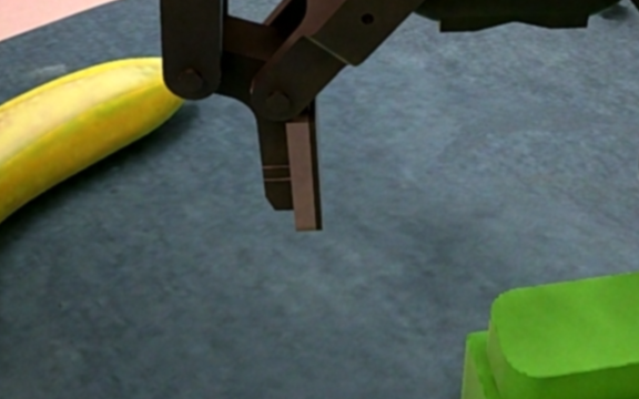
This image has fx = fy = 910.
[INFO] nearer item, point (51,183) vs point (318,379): point (318,379)
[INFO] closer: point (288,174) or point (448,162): point (288,174)
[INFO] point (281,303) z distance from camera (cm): 32.3
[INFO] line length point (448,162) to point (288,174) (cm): 16.4
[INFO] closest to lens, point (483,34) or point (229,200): point (229,200)
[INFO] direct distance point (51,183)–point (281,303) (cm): 10.6
